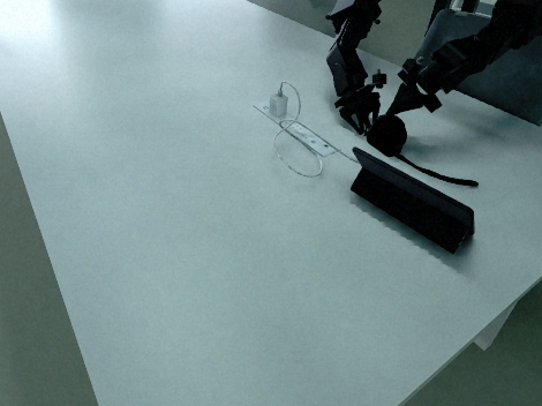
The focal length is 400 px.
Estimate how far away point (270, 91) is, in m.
1.188
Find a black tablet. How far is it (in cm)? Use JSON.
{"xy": [396, 187], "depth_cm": 76.1}
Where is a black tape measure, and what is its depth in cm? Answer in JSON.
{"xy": [390, 135], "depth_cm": 90.2}
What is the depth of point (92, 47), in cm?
140.4
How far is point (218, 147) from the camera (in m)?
0.928
